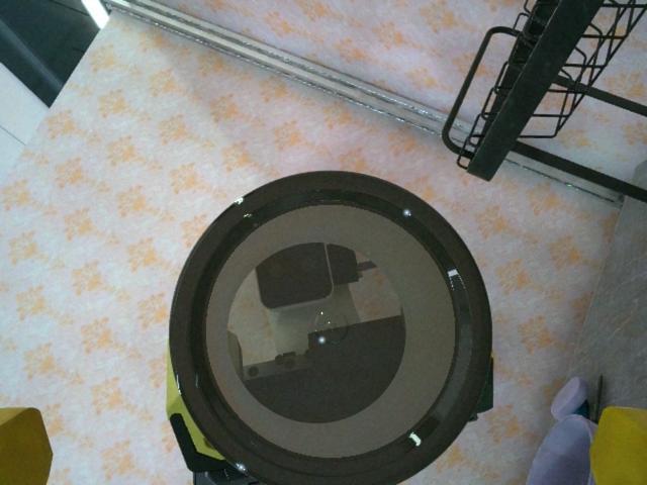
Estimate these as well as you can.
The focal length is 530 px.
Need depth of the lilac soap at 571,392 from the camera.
Somewhere near 0.610 m.

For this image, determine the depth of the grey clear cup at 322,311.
Its depth is about 0.100 m.

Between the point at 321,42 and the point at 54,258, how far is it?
I get 0.554 m.

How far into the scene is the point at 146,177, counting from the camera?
Around 0.884 m.

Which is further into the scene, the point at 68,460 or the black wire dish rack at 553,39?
The point at 68,460 is the farther one.

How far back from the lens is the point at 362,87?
The camera is 0.881 m from the point at 362,87.

